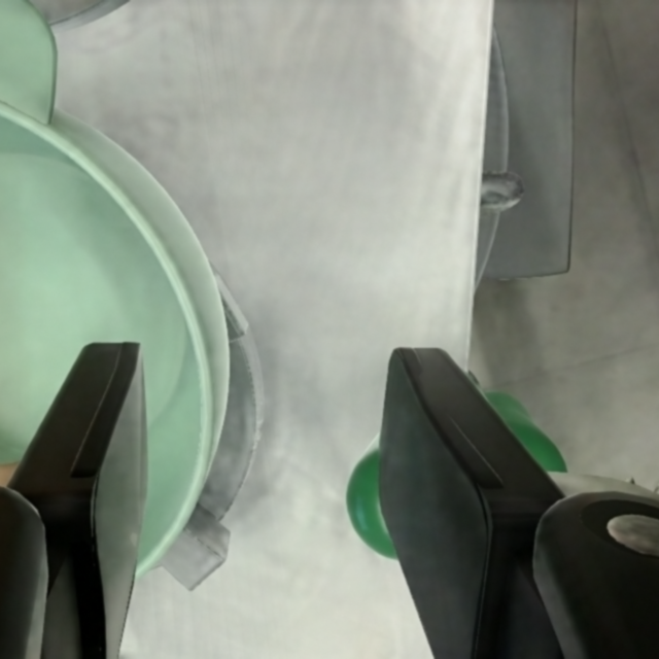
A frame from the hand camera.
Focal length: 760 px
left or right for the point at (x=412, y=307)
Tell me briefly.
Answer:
Right, as far as I can tell.
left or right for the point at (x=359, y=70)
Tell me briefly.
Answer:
Right, as far as I can tell.
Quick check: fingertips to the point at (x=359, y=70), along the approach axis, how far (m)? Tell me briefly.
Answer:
0.122 m ahead.
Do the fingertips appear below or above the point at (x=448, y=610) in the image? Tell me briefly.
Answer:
The fingertips appear above the point at (x=448, y=610) in the image.
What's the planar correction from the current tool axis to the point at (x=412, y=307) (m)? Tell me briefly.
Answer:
It's 0.046 m to the right and 0.023 m down.
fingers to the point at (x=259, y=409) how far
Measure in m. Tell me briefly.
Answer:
It measures 0.131 m.
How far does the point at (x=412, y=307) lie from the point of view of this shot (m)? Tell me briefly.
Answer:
Close to 0.213 m.
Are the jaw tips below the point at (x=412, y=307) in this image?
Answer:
Yes.
